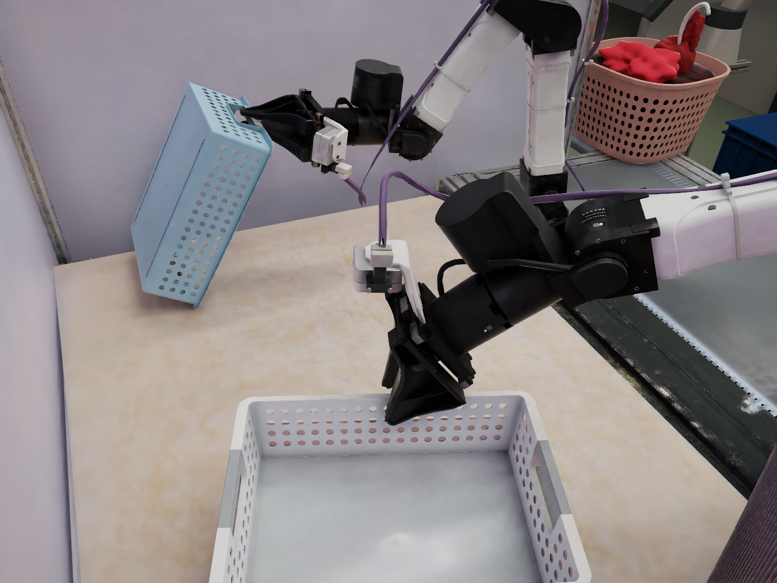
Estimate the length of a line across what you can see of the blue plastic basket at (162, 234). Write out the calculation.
Physical span ≈ 31.5 cm
Edge pixels: (159, 295), (237, 99)
Span in the image = sqrt((237 - 159)^2 + (295 - 99)^2) = 211 px
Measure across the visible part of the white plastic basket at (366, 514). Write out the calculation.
Physical span ≈ 29.3 cm
Edge pixels: (224, 486), (563, 486)
Span in the image = 563 - 224 = 339 px
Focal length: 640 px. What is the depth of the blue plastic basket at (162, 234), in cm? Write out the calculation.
Depth = focal length * physical span / span in the image = 640 * 31.5 / 211 = 95.5 cm
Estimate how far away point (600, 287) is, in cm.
50.0
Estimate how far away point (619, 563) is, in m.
0.67
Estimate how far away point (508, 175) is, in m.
0.52
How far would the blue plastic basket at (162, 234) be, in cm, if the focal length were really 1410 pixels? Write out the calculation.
Depth = focal length * physical span / span in the image = 1410 * 31.5 / 211 = 210.5 cm
